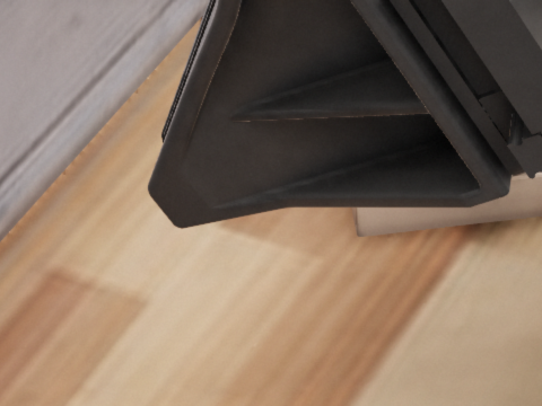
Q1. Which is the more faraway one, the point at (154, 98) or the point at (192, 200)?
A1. The more distant is the point at (154, 98).

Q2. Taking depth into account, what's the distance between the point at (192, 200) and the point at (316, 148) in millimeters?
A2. About 32 millimeters apart.

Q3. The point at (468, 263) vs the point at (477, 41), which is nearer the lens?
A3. That's the point at (477, 41).

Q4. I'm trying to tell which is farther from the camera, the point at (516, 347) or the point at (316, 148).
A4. The point at (516, 347), it's more distant.

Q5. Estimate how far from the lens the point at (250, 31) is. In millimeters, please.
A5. Close to 453 millimeters.

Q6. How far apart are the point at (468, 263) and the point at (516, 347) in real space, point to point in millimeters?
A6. It's about 31 millimeters.

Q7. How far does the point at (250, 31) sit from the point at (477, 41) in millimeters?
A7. approx 54 millimeters

